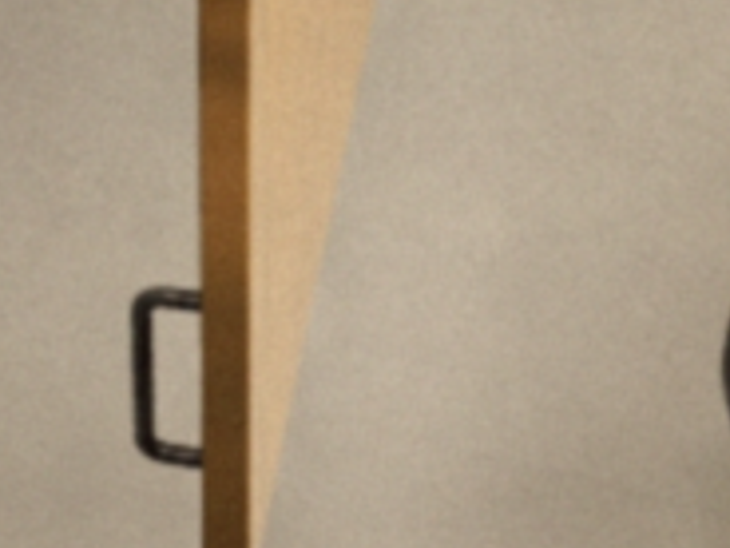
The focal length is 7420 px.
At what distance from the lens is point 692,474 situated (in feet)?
11.667

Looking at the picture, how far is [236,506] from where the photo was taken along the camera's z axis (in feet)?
9.382

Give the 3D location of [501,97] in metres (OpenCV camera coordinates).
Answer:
(0.068, -0.088, 3.694)

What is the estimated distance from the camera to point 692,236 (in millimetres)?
3643

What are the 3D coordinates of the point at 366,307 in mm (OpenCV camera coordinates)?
(1, 16, 3614)

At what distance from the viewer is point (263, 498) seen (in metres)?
2.908

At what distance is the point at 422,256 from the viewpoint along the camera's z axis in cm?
363.3

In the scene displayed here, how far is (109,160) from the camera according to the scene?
3666 mm

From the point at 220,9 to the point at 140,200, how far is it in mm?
1035

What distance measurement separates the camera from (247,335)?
2.771 m

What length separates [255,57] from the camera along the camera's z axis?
8.714 feet

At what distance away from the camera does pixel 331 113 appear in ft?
9.723

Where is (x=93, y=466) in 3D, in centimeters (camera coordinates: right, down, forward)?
(-13.0, 9.2, 355.5)
